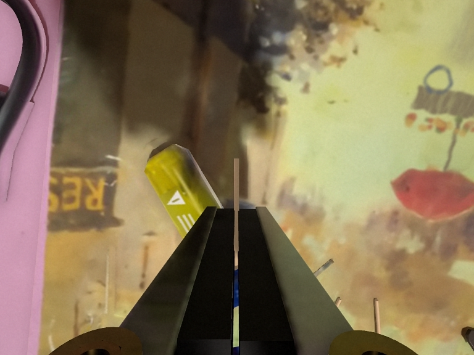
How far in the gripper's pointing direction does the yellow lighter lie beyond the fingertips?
1.1 inches

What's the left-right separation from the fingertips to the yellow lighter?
1.1 inches to the left

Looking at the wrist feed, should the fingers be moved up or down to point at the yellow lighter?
up

